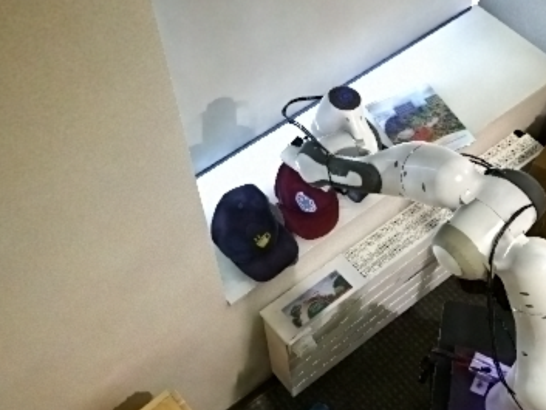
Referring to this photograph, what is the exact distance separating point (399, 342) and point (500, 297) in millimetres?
417

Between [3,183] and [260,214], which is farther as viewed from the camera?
[260,214]

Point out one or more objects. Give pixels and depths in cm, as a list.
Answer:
- printed magazine (413, 113): 223.3 cm
- dark blue cap (266, 246): 191.4 cm

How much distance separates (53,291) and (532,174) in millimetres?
1500

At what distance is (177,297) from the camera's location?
174.9 cm

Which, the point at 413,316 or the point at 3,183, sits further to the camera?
the point at 413,316

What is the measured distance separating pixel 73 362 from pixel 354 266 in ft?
2.817

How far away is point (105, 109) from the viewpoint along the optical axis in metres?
1.208

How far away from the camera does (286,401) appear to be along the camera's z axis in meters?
2.545

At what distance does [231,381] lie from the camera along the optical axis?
2.304 m

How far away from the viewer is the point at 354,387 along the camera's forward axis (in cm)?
256.2

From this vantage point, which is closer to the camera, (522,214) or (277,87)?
(522,214)

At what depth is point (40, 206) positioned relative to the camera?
49.69 inches

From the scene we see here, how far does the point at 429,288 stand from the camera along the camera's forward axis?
253.4cm

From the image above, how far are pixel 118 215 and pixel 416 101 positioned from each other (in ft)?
3.846

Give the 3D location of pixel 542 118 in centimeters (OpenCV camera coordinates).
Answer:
(91.7, -29.5, 250.0)

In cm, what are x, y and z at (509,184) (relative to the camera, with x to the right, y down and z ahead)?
(40.0, -3.4, 123.8)

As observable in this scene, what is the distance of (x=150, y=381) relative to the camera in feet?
6.405
